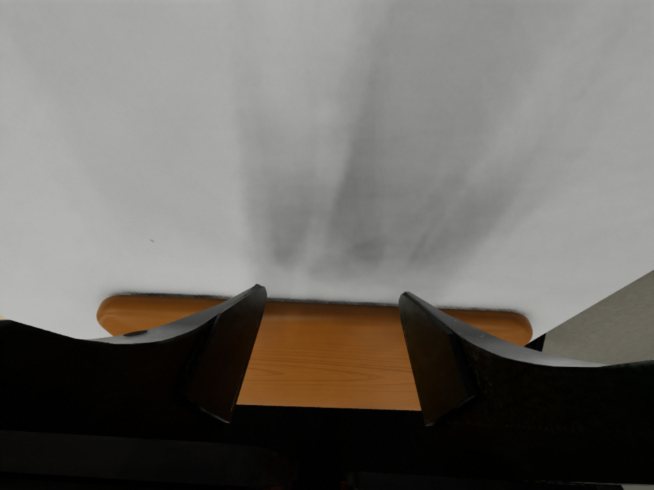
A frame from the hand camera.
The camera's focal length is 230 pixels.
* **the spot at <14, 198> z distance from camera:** 0.130m
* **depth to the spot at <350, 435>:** 1.056m
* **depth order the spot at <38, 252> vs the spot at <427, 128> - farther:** the spot at <38, 252>
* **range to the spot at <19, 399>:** 0.035m
